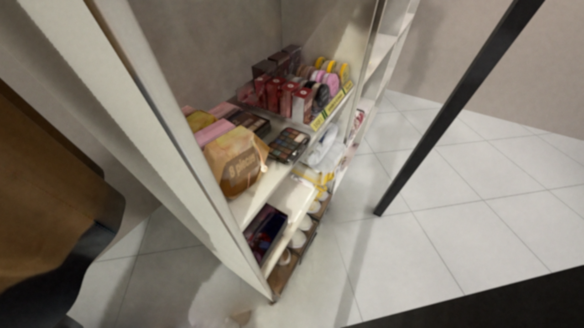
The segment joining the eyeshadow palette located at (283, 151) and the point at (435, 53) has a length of two thousand thirty millimetres.
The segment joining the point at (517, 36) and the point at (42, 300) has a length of eight hundred sixty-five millimetres.
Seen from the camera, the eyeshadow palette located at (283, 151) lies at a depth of four hundred nineteen millimetres.
